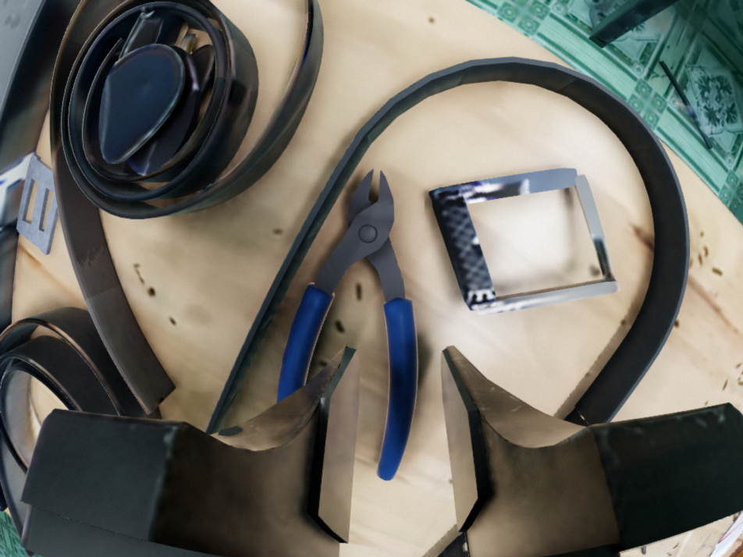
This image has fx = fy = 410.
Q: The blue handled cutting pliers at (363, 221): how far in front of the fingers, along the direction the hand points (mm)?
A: approx. 33 mm
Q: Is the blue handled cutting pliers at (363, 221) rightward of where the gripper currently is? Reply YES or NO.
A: NO
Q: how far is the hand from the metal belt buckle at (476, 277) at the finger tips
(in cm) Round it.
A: approx. 4 cm
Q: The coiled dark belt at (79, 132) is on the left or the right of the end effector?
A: left
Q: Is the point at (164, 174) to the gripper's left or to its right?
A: left
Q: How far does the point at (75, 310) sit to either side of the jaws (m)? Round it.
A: 0.16 m to the left
